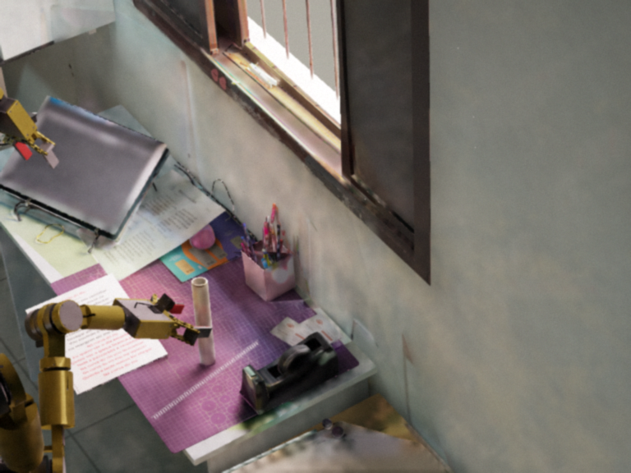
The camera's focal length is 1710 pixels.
- distance from camera to the black tape dispenser at 321,362: 3.5 m
- range the black tape dispenser at 321,362 to the pink pen holder at 266,279: 0.3 m
- viewer distance to the pink pen holder at 266,279: 3.7 m
- depth to the white printed card at 323,328: 3.7 m
- estimated depth of the spot at 310,420: 3.6 m
- the spot at 245,383 depth value: 3.5 m
